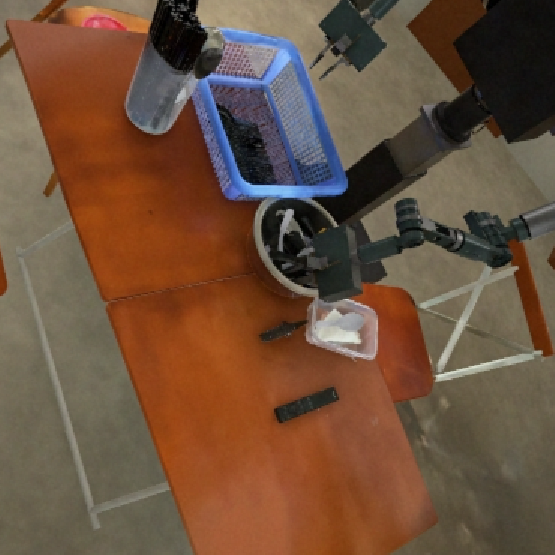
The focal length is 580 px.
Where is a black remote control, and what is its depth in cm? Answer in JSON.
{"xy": [282, 413], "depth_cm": 124.9}
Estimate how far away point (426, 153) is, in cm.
170.1
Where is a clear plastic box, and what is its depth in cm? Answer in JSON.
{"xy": [366, 338], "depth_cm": 142.7}
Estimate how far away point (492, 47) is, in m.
1.468
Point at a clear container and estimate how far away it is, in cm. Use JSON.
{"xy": [149, 101], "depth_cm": 127.0}
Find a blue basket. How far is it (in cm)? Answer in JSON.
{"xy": [239, 185], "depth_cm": 127.8}
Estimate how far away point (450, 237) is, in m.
1.227
